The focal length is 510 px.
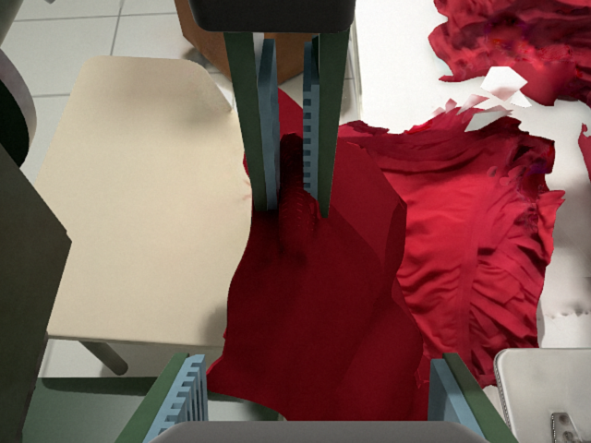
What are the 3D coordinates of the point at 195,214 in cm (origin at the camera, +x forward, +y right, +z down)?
(96.8, -18.8, -1.3)

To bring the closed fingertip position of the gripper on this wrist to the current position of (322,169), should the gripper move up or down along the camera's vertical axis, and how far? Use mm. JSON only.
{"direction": "up", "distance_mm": 57}

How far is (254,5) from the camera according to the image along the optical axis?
0.07 meters

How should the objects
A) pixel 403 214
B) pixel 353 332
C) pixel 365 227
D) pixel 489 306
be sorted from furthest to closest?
pixel 489 306
pixel 403 214
pixel 365 227
pixel 353 332

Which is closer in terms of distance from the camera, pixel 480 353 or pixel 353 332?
pixel 353 332

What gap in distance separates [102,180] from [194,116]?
230 mm

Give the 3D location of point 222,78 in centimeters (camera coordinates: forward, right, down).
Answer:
(187.7, -26.8, -52.1)

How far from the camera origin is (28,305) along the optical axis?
0.29 m

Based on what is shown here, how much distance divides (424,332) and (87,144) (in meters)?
0.82

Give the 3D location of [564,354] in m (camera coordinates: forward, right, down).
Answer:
(0.422, 0.227, 0.113)

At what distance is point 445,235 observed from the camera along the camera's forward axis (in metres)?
0.48

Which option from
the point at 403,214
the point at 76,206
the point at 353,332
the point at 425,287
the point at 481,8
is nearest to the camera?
the point at 353,332

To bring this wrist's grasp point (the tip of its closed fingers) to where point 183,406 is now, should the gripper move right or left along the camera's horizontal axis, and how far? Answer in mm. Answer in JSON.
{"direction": "left", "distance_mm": 27}

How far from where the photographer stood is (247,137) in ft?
0.44

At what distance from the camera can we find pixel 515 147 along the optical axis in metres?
0.52

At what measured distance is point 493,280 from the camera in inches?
18.02

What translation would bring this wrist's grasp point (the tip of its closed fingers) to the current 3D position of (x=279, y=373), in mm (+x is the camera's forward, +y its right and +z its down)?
(15, -9, -2)

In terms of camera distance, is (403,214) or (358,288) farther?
(403,214)

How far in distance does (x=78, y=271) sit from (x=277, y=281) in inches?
33.88

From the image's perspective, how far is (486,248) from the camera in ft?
1.53

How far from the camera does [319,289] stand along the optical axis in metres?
0.15

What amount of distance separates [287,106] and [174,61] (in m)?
1.03

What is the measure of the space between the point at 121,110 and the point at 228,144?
24.9 centimetres

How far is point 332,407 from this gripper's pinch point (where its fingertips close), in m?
0.12

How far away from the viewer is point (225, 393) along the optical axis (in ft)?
0.44

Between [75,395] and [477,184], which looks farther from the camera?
[75,395]

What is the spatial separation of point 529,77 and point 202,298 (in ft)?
2.03
